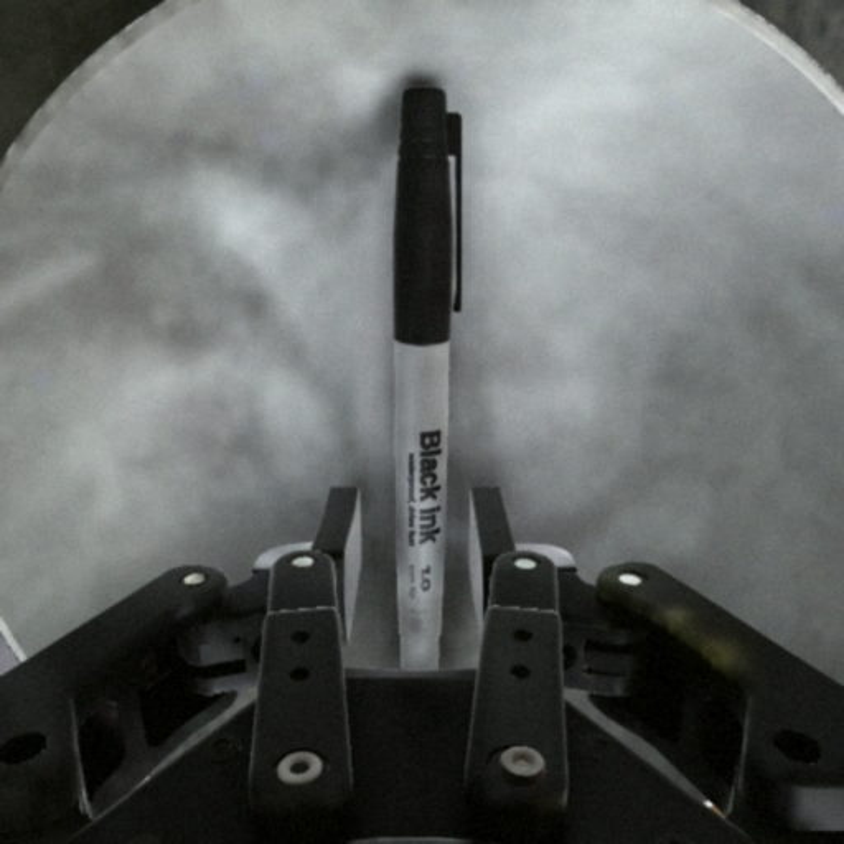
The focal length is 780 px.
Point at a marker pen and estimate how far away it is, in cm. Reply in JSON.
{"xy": [416, 478], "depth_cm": 17.3}
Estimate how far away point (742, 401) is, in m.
0.175
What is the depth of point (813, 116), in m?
0.117
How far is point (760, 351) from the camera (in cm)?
16.8
